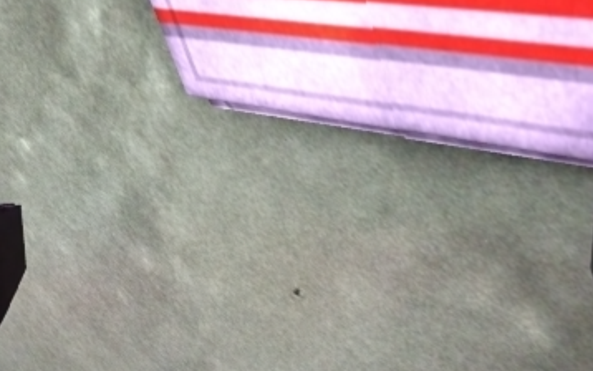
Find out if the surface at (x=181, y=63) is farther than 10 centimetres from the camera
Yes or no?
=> yes
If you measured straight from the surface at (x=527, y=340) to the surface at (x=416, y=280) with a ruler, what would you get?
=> It comes to 3.6 centimetres.
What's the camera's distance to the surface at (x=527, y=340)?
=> Somewhere near 27.0 centimetres.
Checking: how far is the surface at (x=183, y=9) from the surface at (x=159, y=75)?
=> Approximately 5.1 centimetres.
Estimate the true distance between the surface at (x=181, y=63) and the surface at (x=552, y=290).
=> I'd say 11.7 centimetres.
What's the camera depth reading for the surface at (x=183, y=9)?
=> 25.3 centimetres or so.
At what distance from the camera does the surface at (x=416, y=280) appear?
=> It's 28.4 centimetres away.
